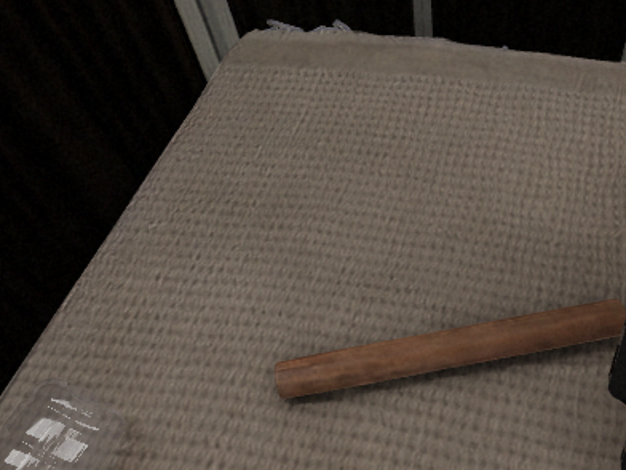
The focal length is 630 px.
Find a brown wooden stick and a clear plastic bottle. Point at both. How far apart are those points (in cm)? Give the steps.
Brown wooden stick: at (387, 355), depth ≈ 41.6 cm
Clear plastic bottle: at (21, 462), depth ≈ 35.4 cm
Difference across the image ≈ 20.9 cm
Depth difference = 41.6 − 35.4 = 6.2 cm
Straight-line distance = √(difference across the image² + depth difference²) = √(20.9² + 6.2²) = 21.8 cm
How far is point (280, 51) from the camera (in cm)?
65.5
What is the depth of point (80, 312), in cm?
48.6
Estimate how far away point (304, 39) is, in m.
0.67
